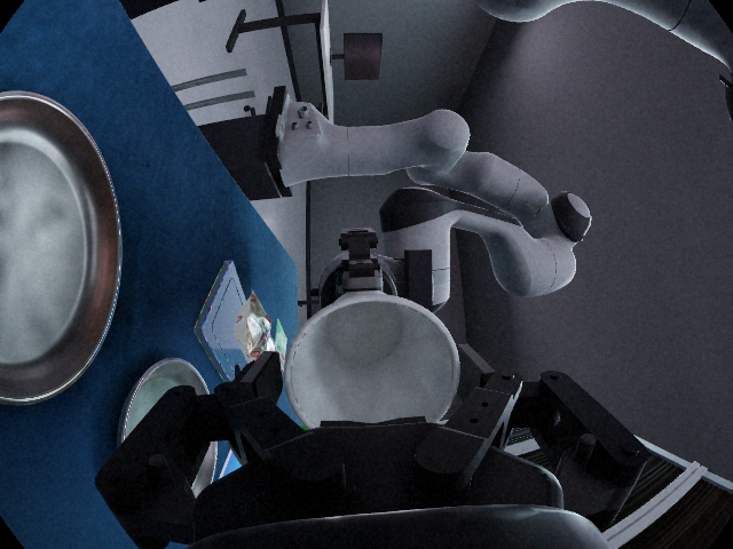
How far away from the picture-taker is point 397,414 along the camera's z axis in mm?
143

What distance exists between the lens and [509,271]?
47.1 cm

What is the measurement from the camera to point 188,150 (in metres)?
0.24

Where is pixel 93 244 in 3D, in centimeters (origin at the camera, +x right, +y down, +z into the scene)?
(-16.0, -1.8, 12.5)

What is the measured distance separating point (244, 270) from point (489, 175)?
513 millimetres

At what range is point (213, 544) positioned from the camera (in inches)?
0.80

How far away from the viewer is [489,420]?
0.07 meters

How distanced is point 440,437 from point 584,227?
62.0cm

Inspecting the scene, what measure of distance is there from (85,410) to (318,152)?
564 mm

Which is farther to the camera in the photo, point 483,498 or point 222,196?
point 222,196

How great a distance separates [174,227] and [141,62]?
0.15 metres

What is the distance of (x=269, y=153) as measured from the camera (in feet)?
1.70

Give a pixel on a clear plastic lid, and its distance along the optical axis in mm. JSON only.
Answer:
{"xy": [209, 323], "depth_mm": 272}

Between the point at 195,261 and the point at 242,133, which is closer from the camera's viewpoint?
the point at 195,261

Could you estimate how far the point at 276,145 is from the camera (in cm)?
52.4

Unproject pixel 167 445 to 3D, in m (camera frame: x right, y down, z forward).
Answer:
(-0.056, 0.048, 0.063)

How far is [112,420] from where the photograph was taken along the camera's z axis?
12.6cm

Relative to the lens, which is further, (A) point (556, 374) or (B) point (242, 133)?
(B) point (242, 133)
